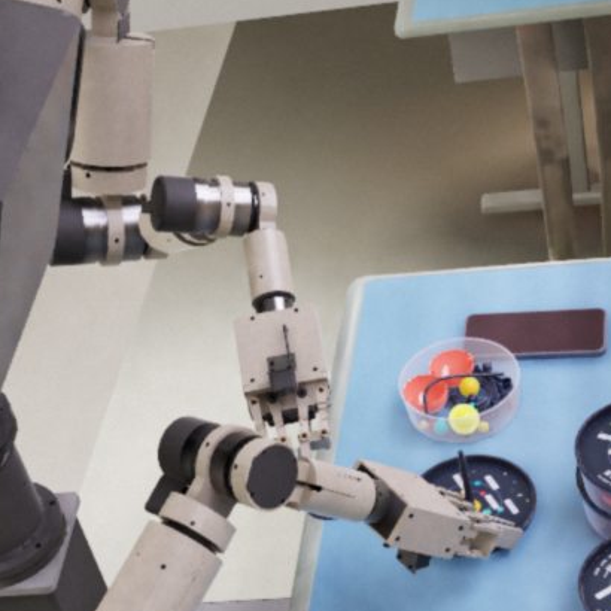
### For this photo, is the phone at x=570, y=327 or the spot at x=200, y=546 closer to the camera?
The spot at x=200, y=546.

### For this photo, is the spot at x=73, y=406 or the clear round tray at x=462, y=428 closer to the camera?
The clear round tray at x=462, y=428.

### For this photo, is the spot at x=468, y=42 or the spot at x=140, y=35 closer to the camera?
The spot at x=140, y=35.

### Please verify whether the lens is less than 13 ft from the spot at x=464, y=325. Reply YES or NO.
YES.

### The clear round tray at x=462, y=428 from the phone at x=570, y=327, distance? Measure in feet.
0.6 ft.

